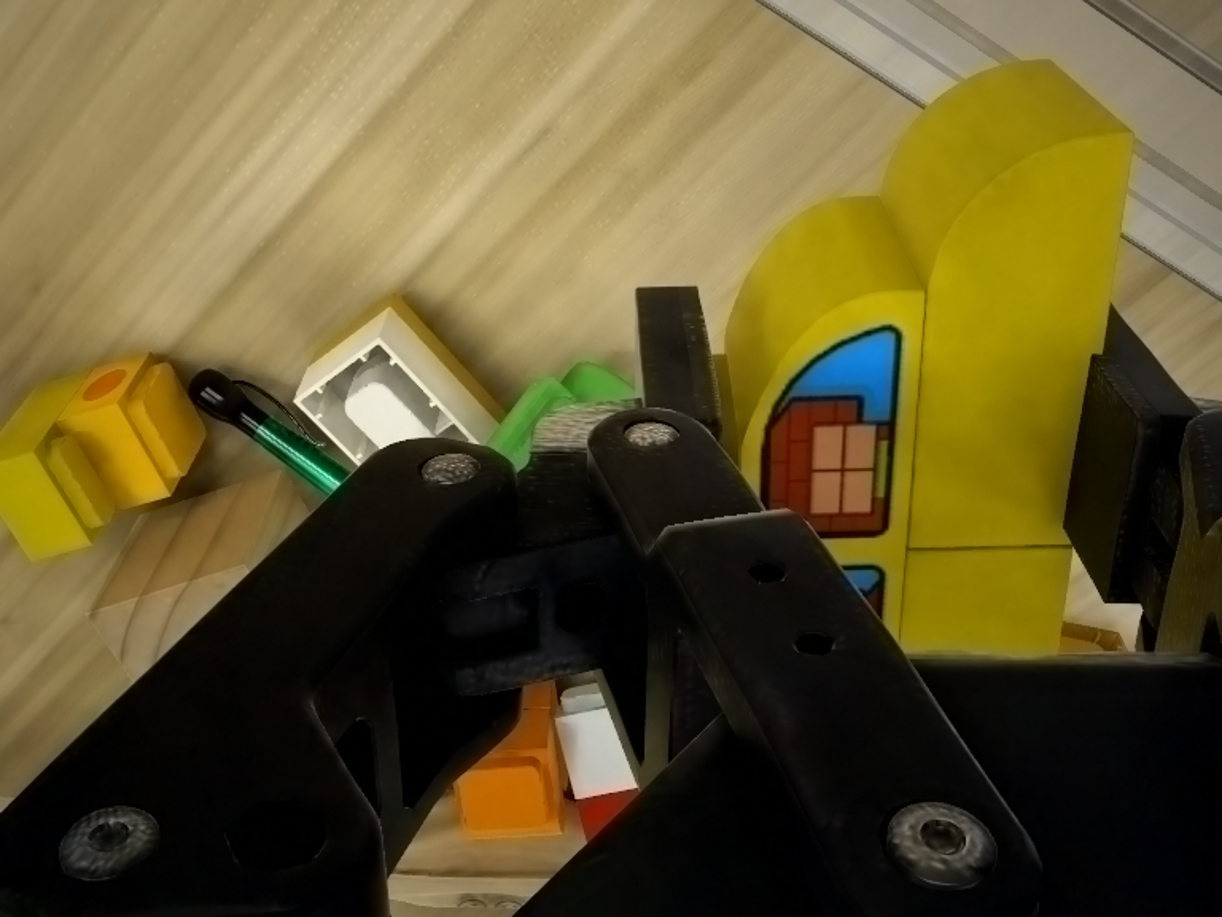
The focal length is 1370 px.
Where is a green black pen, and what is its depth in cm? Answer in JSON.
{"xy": [282, 444], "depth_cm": 39.7}
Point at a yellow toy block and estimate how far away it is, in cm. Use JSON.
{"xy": [110, 414], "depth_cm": 37.5}
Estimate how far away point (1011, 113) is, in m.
0.147
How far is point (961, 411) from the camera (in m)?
0.149
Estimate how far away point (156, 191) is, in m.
0.376
